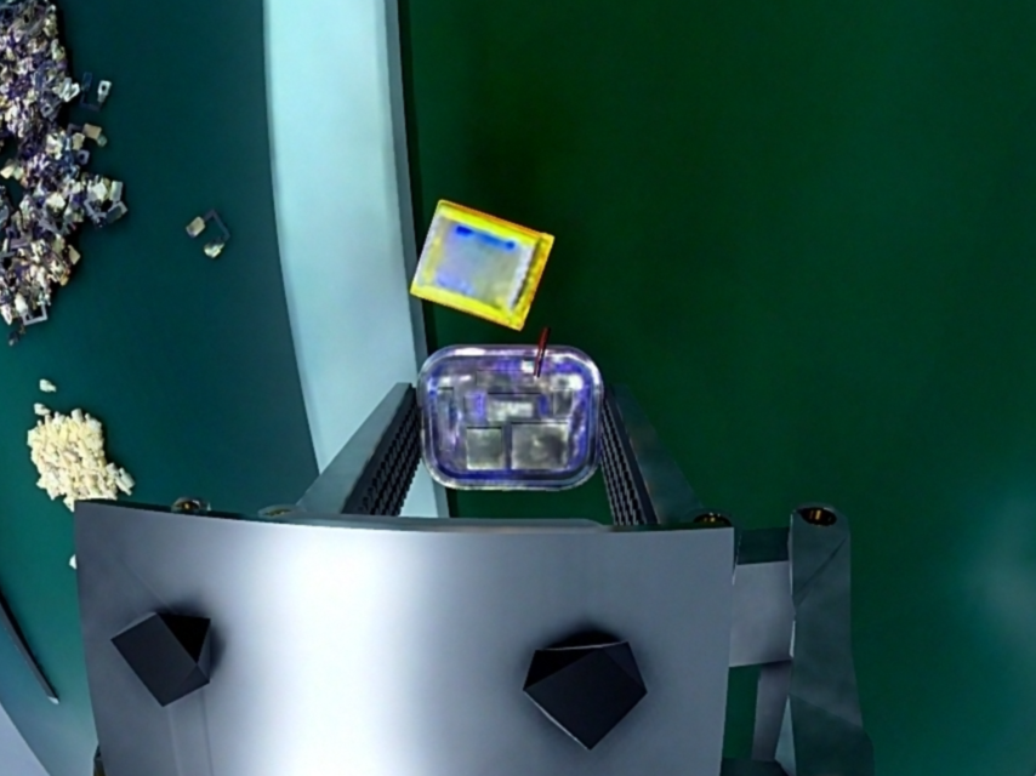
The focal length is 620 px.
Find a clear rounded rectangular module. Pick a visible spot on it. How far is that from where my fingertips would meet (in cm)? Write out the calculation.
Where the fingertips would meet: at (510, 418), depth ~ 17.6 cm
Clear rounded rectangular module: at (522, 422), depth ~ 16.9 cm
Ahead = object depth - fingertip depth = 16.9 - 17.6 = -0.7 cm
Right of the fingertips ~ 0.3 cm
Down from the fingertips ~ 0.0 cm
Straight-line distance = sqrt(ahead**2 + right**2 + down**2) = sqrt((-0.7)**2 + 0.3**2 + 0.0**2) = 0.8 cm
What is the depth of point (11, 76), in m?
0.162
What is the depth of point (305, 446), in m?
0.208
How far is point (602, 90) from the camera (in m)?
0.195
